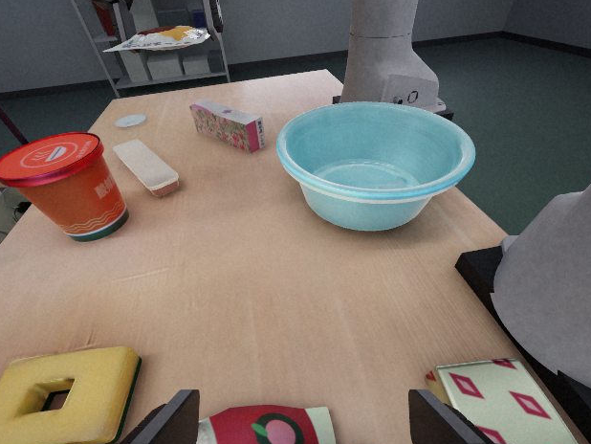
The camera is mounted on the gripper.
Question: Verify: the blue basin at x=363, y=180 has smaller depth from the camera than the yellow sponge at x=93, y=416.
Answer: no

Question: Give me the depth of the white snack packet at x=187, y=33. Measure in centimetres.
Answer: 25.9 centimetres

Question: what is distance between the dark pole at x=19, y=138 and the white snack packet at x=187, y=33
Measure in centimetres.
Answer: 136.6 centimetres

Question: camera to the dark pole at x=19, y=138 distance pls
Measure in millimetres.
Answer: 1136 millimetres

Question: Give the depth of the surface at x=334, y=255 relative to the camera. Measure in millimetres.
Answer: 334 millimetres

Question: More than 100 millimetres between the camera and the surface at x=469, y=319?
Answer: yes

